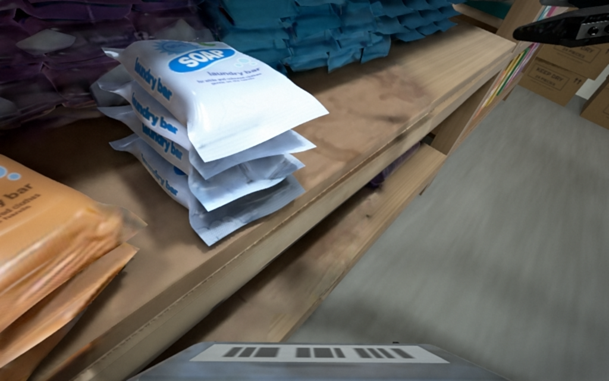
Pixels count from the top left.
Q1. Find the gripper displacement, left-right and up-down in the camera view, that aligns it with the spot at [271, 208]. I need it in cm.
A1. 2.5 centimeters to the left, then 4.7 centimeters up

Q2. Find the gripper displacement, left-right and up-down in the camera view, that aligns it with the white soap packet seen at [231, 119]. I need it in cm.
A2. 4.0 centimeters to the left, then 11.0 centimeters up

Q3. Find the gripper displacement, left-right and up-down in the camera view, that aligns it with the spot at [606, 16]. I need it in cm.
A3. 19.0 centimeters to the right, then 17.5 centimeters up

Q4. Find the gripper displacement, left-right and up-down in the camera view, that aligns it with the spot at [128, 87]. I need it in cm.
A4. 12.0 centimeters to the left, then 13.3 centimeters up

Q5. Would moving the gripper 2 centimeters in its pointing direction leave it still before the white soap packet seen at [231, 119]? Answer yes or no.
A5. Yes

